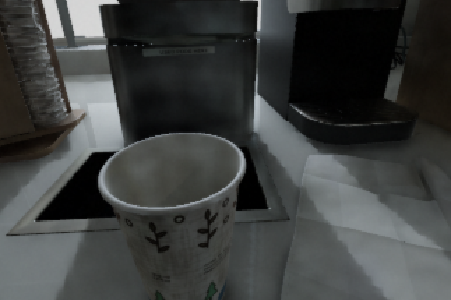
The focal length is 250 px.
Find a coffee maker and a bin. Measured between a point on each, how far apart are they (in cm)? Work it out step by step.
Coffee maker: pixel (333, 49), depth ≈ 45.4 cm
Bin: pixel (201, 30), depth ≈ 36.7 cm
Offset in the image plane ≈ 23.5 cm
Depth offset = 45.4 - 36.7 = 8.7 cm
Straight-line distance = sqrt(offset in the image plane^2 + depth offset^2) = sqrt(23.5^2 + 8.7^2) = 25.1 cm
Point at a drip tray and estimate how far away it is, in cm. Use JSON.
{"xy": [335, 131], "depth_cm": 38.8}
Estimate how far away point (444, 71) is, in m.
0.436
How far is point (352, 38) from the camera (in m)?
0.451
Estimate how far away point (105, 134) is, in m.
0.476
